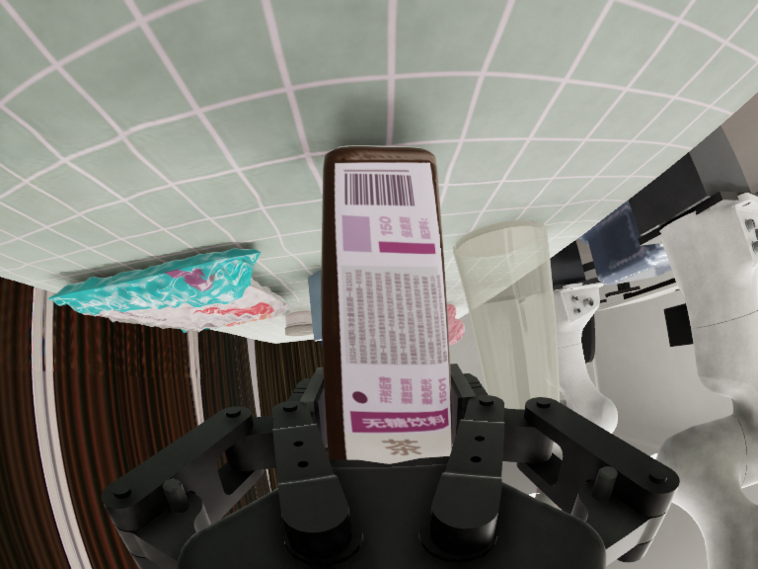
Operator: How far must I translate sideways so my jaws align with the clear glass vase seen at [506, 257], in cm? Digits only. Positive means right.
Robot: 10.4
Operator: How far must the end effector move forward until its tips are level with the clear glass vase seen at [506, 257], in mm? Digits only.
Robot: 150
